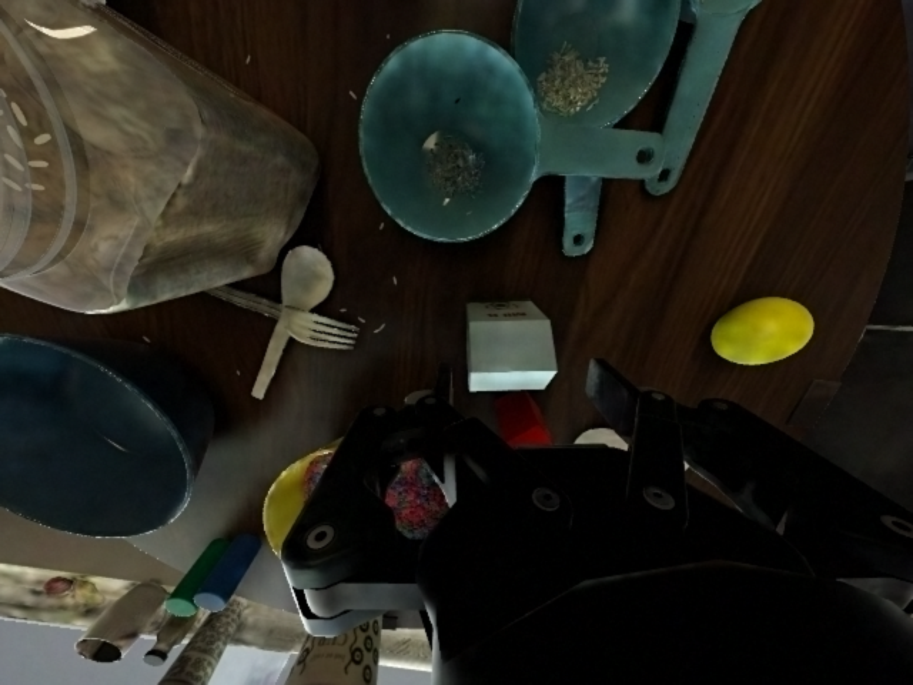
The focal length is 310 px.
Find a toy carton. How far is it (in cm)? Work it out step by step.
Position in the image: (527, 343)
Opposite edges: (466, 345), (553, 342)
Size in the image = √((553 − 466)² + (345 − 342)²) = 87 px
Real size ≈ 5.2 cm
Depth = focal length × real size / size in the image = 310 × 5.2 / 87 = 18.5 cm
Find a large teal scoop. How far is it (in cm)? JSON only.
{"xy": [474, 151], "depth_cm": 20.2}
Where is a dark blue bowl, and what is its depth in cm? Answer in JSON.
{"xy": [76, 417], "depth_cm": 27.1}
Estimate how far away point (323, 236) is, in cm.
22.4
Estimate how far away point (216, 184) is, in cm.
12.8
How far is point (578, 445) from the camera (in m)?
0.10
